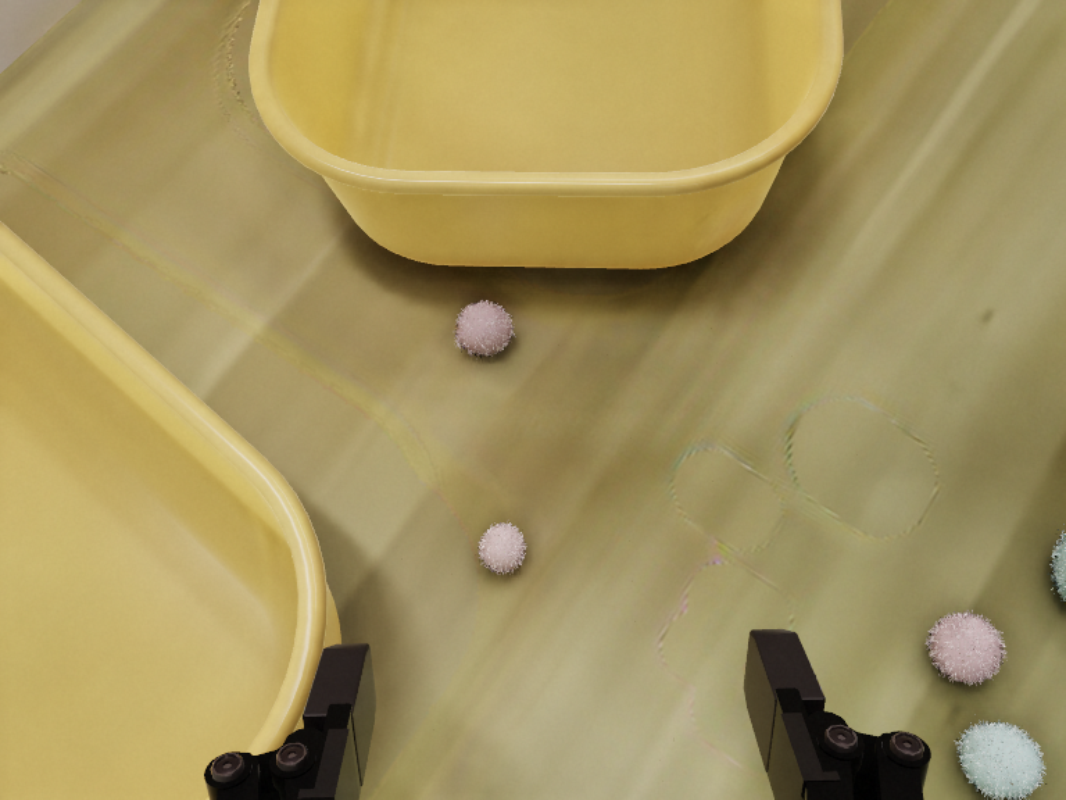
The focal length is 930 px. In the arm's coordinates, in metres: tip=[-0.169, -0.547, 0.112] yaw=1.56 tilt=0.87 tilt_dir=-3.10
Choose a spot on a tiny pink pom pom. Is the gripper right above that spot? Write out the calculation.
Tiny pink pom pom: pixel (496, 547)
Where the gripper would land: (576, 705)
Offset right in the image ≈ -0.019 m
Offset up in the image ≈ 0.042 m
Image right, in the arm's axes = (cos(yaw), sin(yaw)) = (cos(1.56), sin(1.56)) = (0.011, 1.000)
Image up, in the arm's axes = (-sin(yaw), cos(yaw)) = (-1.000, 0.011)
Move = offset right × image right + offset up × image up = -0.019 × (0.011, 1.000) + 0.042 × (-1.000, 0.011) = (-0.042, -0.019) m
Target = tip + move = (-0.169, -0.547) + (-0.042, -0.019) = (-0.211, -0.566) m
Distance to move = √((-0.042)² + (-0.019)²) = 0.046 m
Lined up (within 0.02 m)? 0.046 ≥ 0.02, so no
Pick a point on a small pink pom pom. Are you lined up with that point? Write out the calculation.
Small pink pom pom: pixel (475, 328)
Where the gripper would land: (576, 705)
Offset right in the image ≈ -0.024 m
Offset up in the image ≈ 0.110 m
Image right, in the arm's axes = (cos(yaw), sin(yaw)) = (cos(1.56), sin(1.56)) = (0.011, 1.000)
Image up, in the arm's axes = (-sin(yaw), cos(yaw)) = (-1.000, 0.011)
Move = offset right × image right + offset up × image up = -0.024 × (0.011, 1.000) + 0.110 × (-1.000, 0.011) = (-0.110, -0.023) m
Target = tip + move = (-0.169, -0.547) + (-0.110, -0.023) = (-0.279, -0.570) m
Distance to move = √((-0.110)² + (-0.023)²) = 0.112 m
Lined up (within 0.02 m)? 0.112 ≥ 0.02, so no
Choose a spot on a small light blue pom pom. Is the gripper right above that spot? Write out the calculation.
Small light blue pom pom: pixel (997, 749)
Where the gripper would land: (576, 705)
Offset right in the image ≈ 0.102 m
Offset up in the image ≈ -0.016 m
Image right, in the arm's axes = (cos(yaw), sin(yaw)) = (cos(1.56), sin(1.56)) = (0.011, 1.000)
Image up, in the arm's axes = (-sin(yaw), cos(yaw)) = (-1.000, 0.011)
Move = offset right × image right + offset up × image up = 0.102 × (0.011, 1.000) + (-0.016) × (-1.000, 0.011) = (0.017, 0.102) m
Target = tip + move = (-0.169, -0.547) + (0.017, 0.102) = (-0.152, -0.445) m
Distance to move = √(0.017² + 0.102²) = 0.103 m
Lined up (within 0.02 m)? 0.103 ≥ 0.02, so no
